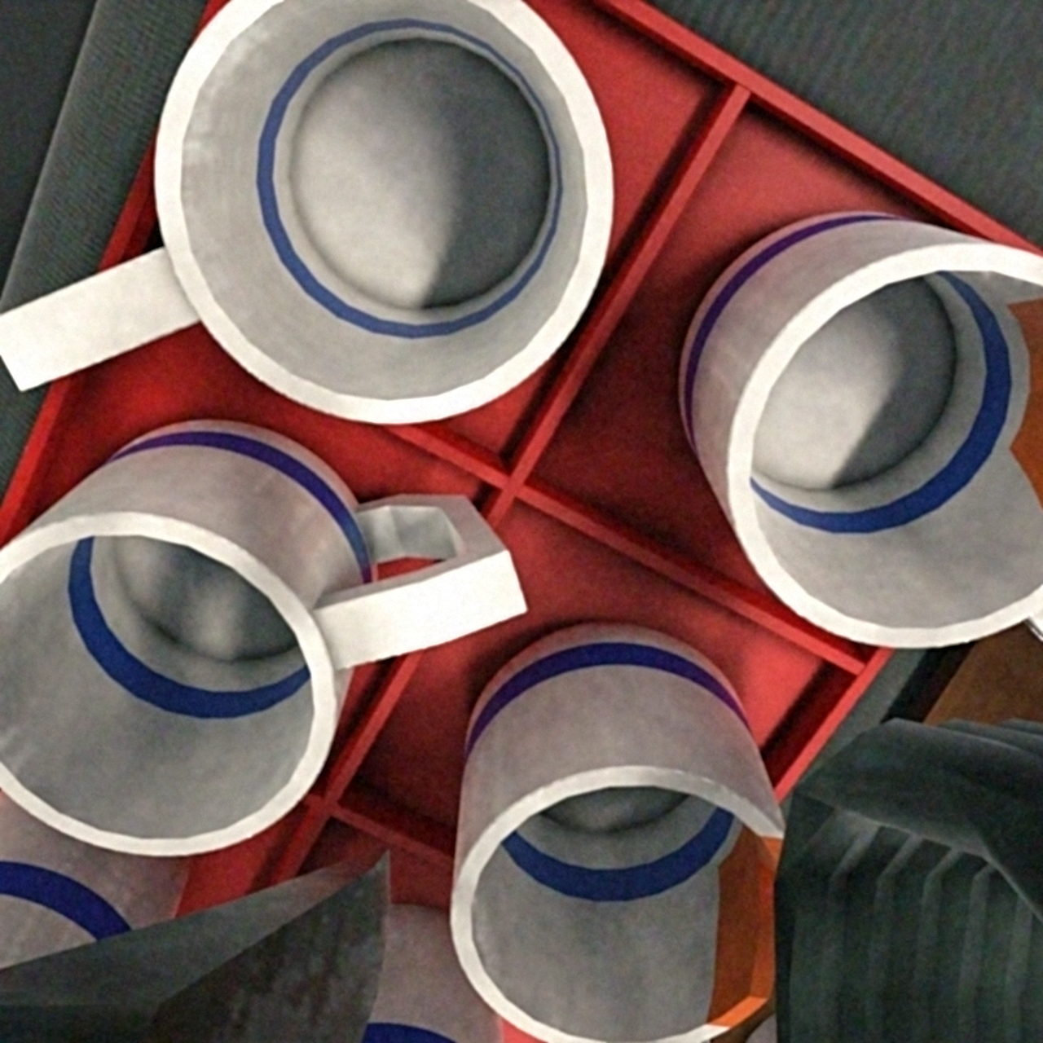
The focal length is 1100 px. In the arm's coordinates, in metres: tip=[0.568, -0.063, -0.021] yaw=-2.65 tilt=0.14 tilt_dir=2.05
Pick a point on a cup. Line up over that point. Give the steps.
Cup: at (357, 130)
Spot straight below the gripper: (598, 668)
Offset right in the image ≈ -0.042 m
Offset up in the image ≈ 0.099 m
Image right, in the arm's axes = (cos(yaw), sin(yaw)) = (cos(-2.65), sin(-2.65)) = (-0.882, -0.472)
Image up, in the arm's axes = (-sin(yaw), cos(yaw)) = (0.472, -0.882)
Move = offset right × image right + offset up × image up = -0.042 × (-0.882, -0.472) + 0.099 × (0.472, -0.882) = (0.084, -0.067) m
Target = tip + move = (0.568, -0.063) + (0.084, -0.067) = (0.652, -0.130) m
Distance to move = √(0.084² + (-0.067)²) = 0.107 m
Already lined up (within 0.02 m)? 0.107 ≥ 0.02, so no
